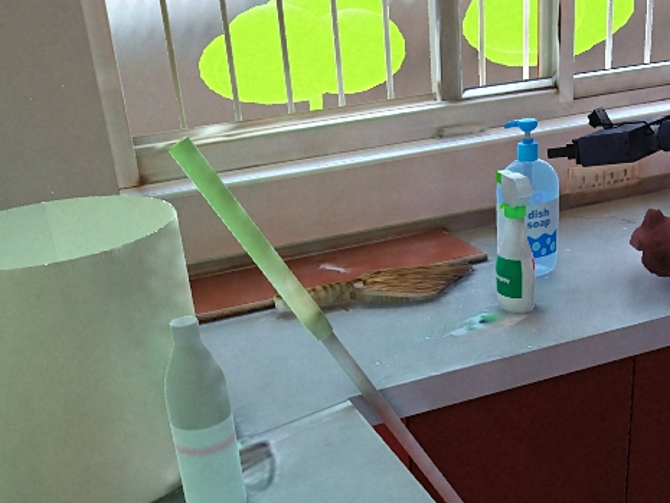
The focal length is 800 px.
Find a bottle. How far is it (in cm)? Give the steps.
Location: (193, 369)
Endpoints: (170, 424), (231, 414)
Size in pixels = √((231 - 170)² + (424 - 414)²) = 62 px
True size ≈ 6.2 cm
Depth = focal length × true size / size in pixels = 800 × 6.2 / 62 = 80.0 cm
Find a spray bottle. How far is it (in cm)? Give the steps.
Location: (513, 288)
Endpoints: (515, 173), (515, 314)
Size in pixels = 314 - 173 = 141 px
True size ≈ 22.5 cm
Depth = focal length × true size / size in pixels = 800 × 22.5 / 141 = 127.7 cm
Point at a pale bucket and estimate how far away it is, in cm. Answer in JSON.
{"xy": [78, 286], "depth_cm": 76.8}
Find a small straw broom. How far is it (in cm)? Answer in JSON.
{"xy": [402, 290], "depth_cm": 138.8}
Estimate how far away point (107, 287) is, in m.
0.785
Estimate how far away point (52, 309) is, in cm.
76.6
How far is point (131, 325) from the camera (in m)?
0.813
